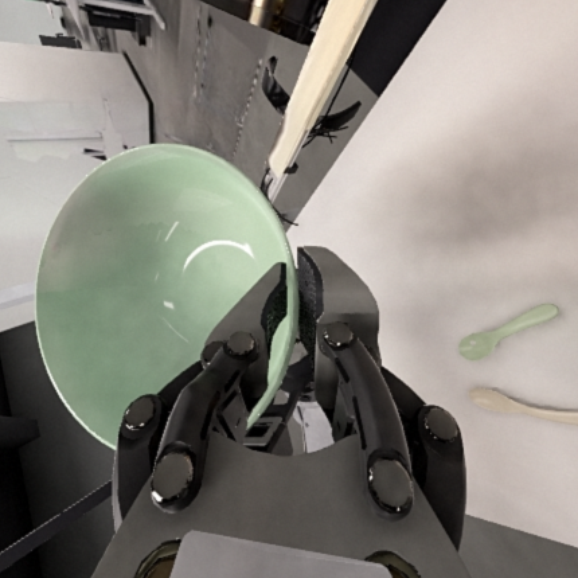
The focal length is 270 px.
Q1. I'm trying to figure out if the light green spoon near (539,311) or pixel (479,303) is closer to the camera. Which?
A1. the light green spoon near (539,311)

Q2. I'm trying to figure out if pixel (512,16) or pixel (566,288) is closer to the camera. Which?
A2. pixel (512,16)

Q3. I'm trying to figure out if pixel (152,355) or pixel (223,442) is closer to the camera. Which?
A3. pixel (223,442)

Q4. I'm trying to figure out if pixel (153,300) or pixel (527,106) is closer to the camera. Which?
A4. pixel (153,300)

